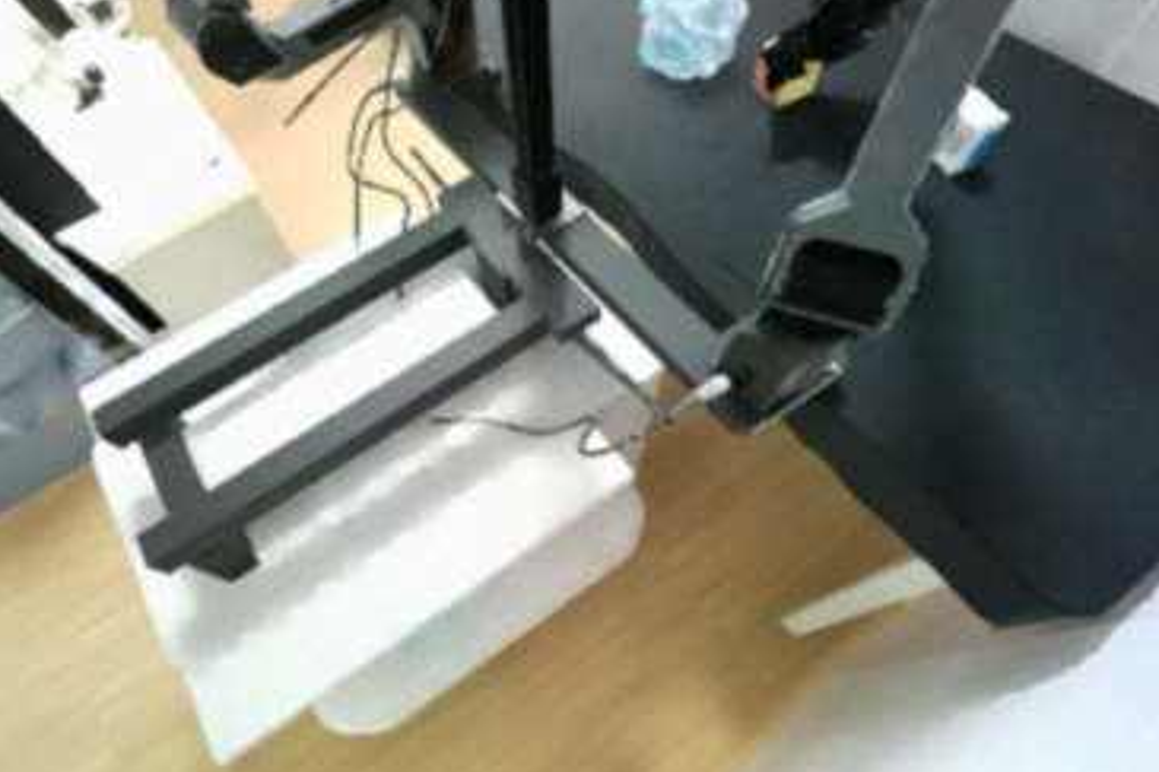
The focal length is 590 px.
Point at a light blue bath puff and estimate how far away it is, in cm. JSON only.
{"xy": [674, 46], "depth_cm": 78.4}
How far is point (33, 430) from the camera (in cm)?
139.1
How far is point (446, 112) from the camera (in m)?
0.79
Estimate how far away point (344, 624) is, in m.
0.67
